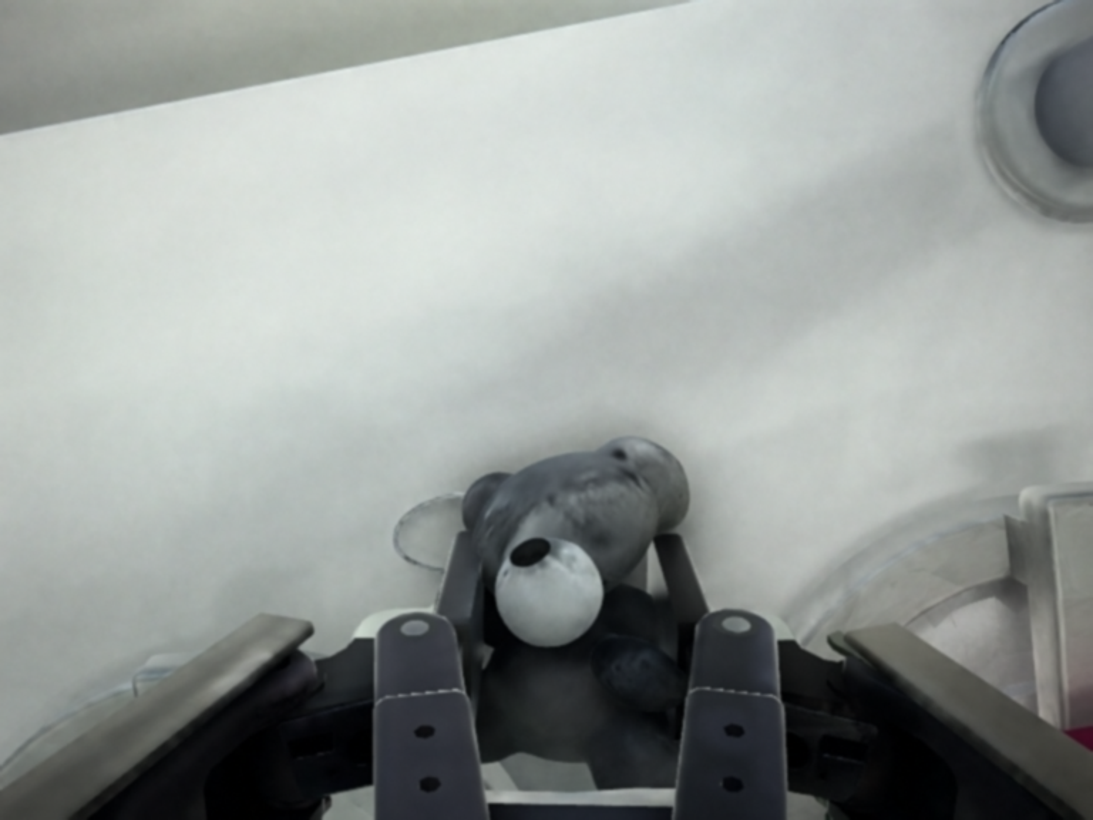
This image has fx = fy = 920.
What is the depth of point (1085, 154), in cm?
17.6
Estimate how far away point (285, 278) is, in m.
0.187
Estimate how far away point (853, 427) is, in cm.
19.1
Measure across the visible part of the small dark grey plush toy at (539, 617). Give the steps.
Actual size ≈ 5.4 cm
Edges: (537, 757), (542, 460)
Size in the image = sqrt((542 - 537)^2 + (757 - 460)^2) = 297 px
